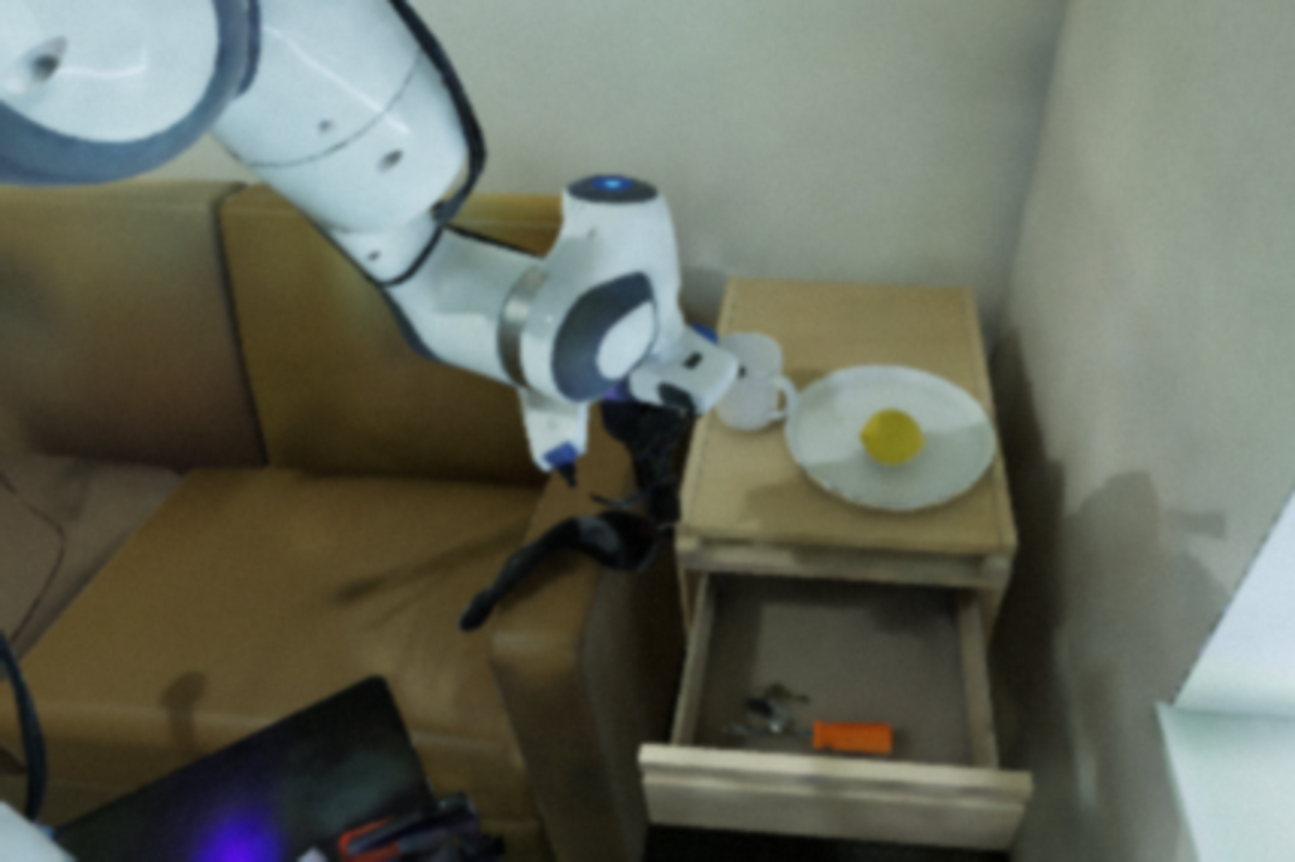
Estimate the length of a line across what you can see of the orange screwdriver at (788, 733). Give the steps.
Real size ≈ 18.9 cm
Opposite edges: (723, 731), (892, 738)
Size in the image = sqrt((892 - 723)^2 + (738 - 731)^2) = 169 px
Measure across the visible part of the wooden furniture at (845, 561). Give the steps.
Real size ≈ 38.3 cm
Opposite edges: (675, 551), (1010, 572)
Size in the image = sqrt((1010 - 675)^2 + (572 - 551)^2) = 336 px
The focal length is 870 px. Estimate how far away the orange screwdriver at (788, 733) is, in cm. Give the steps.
Distance from the camera = focal length * real size / size in the image = 870 * 18.9 / 169 = 97.3 cm
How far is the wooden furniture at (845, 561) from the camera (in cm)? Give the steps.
Distance from the camera = focal length * real size / size in the image = 870 * 38.3 / 336 = 99.2 cm
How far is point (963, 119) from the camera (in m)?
1.403
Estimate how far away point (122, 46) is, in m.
0.234
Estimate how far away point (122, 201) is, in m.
1.322
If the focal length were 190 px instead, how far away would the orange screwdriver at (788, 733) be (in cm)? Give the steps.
Distance from the camera = focal length * real size / size in the image = 190 * 18.9 / 169 = 21.2 cm
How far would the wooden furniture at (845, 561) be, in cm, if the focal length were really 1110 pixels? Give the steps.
Distance from the camera = focal length * real size / size in the image = 1110 * 38.3 / 336 = 126.5 cm
